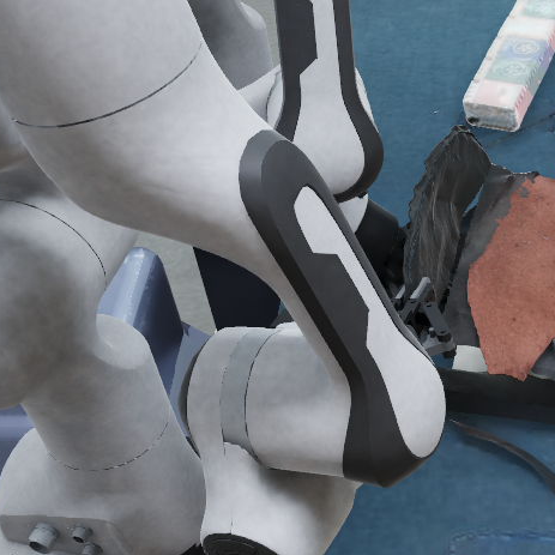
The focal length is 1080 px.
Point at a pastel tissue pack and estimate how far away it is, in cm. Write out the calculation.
Location: (490, 88)
Edge pixels: (489, 47), (543, 74)
Size in pixels = √((543 - 489)² + (74 - 47)²) = 60 px
Physical size ≈ 8.4 cm
Distance from the camera = focal length · physical size / size in pixels = 1080 · 8.4 / 60 = 151.2 cm
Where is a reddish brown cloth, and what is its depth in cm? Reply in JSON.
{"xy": [553, 278], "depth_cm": 107.3}
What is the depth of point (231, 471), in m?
0.715
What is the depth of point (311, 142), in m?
0.910
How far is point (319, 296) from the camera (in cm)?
60.8
